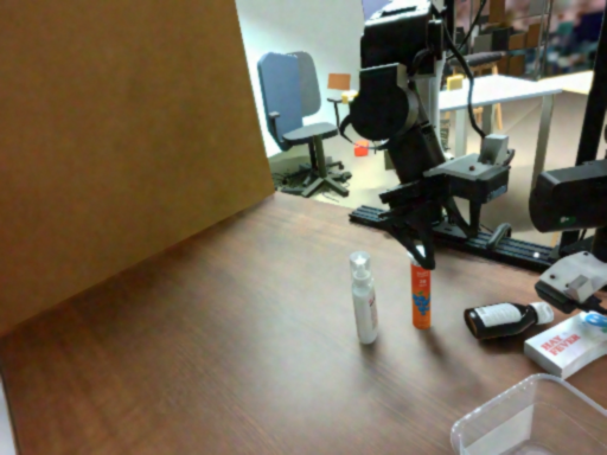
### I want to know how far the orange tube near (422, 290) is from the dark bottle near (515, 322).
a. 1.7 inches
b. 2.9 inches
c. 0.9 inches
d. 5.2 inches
d. 5.2 inches

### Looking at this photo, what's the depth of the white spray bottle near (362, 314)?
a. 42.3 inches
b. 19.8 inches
b. 19.8 inches

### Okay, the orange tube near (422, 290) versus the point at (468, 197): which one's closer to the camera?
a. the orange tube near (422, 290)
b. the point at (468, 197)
b. the point at (468, 197)

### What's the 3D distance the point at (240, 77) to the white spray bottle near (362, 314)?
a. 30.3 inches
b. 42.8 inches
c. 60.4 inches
a. 30.3 inches

